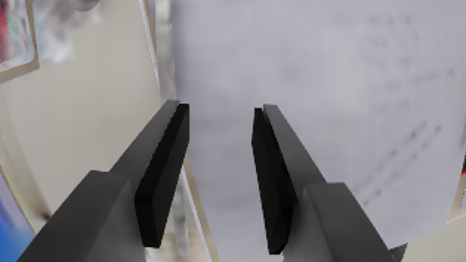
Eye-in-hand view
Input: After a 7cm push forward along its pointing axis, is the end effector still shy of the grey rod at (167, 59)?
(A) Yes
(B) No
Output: (B)
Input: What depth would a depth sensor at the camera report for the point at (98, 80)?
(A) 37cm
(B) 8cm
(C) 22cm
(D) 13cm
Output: (D)
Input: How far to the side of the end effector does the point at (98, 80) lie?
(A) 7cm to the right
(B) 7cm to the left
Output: (B)
